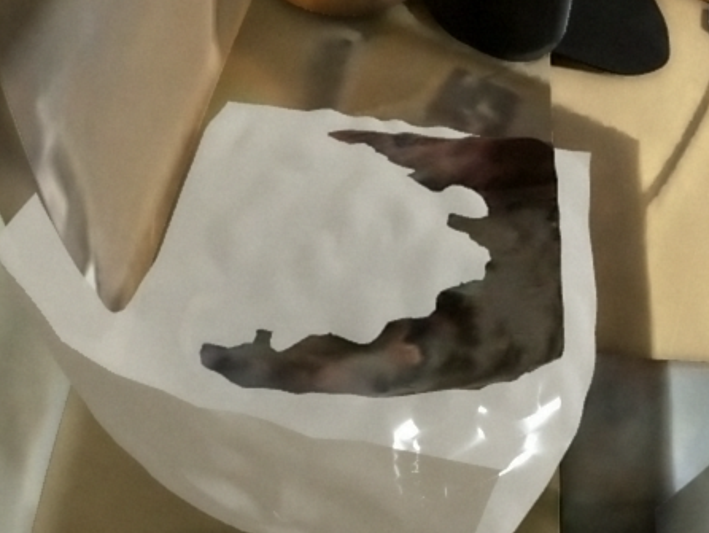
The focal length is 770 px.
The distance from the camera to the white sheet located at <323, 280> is 36.7 centimetres.
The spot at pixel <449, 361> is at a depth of 34.4 centimetres.
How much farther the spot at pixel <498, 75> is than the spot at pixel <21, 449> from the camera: 18.9 centimetres.
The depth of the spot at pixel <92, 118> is 28.9 centimetres.
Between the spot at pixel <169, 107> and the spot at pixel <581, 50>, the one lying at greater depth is the spot at pixel <581, 50>.
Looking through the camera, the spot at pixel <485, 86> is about 49.8 centimetres away.
